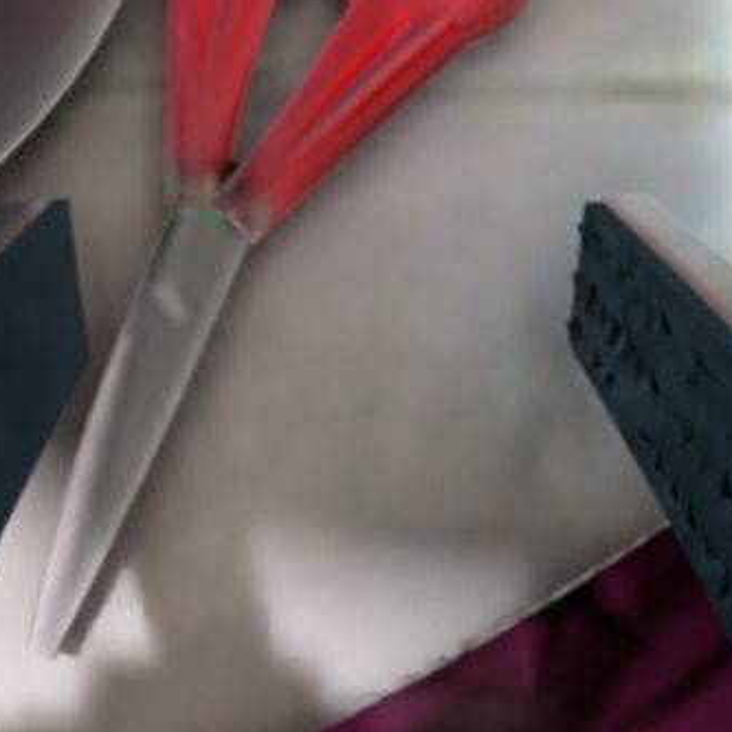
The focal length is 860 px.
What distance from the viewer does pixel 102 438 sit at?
105 millimetres

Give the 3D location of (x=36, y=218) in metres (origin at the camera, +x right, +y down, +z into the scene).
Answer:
(-0.034, -0.015, 0.083)

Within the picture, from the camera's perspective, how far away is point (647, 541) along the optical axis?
0.084 meters

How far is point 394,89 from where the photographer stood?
0.375 feet

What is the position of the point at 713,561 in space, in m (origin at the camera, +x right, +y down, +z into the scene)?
(0.026, 0.015, 0.060)

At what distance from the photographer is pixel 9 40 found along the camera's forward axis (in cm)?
8.8

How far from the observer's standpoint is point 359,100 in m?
0.112

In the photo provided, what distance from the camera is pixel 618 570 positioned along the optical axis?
85mm

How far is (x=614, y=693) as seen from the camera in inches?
3.28

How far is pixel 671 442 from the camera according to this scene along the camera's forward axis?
0.070 metres
